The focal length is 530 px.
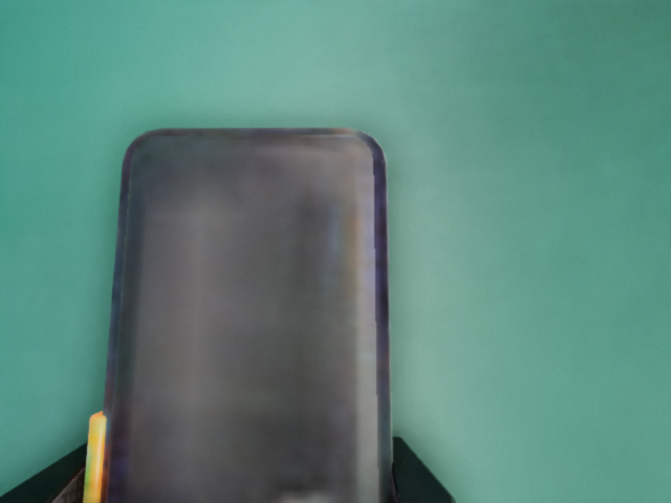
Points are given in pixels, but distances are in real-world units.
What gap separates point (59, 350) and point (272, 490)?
0.050m

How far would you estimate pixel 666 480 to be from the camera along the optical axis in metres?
0.098

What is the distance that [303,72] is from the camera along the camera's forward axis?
0.361 ft

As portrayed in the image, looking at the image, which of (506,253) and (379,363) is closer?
(379,363)

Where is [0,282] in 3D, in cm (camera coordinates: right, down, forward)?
(-6.4, 0.6, 10.2)

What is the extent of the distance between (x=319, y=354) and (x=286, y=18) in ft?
0.235

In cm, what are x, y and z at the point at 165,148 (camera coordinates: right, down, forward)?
(-2.9, -1.7, 9.0)

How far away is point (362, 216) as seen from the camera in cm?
8.7

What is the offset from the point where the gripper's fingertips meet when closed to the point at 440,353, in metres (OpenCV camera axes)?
(0.034, -0.011, 0.010)

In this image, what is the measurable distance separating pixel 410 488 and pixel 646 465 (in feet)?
0.171

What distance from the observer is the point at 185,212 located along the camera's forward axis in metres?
0.089

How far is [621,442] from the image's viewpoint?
99 millimetres

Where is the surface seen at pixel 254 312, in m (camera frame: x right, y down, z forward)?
(-0.013, 0.010, 0.086)

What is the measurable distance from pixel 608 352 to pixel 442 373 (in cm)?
3.2

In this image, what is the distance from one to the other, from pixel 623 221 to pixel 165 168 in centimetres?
8.8

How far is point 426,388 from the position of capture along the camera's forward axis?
100 millimetres

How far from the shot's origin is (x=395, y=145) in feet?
0.354

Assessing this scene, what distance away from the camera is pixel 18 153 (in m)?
0.106

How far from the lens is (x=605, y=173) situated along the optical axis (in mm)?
107

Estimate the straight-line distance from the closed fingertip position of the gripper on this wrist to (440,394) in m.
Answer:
0.035

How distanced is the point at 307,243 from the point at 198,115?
1.60 inches

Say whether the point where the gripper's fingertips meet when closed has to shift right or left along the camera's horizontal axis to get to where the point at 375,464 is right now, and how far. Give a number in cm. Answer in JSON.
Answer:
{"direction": "right", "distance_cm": 2.0}

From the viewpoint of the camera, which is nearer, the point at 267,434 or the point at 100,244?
the point at 267,434
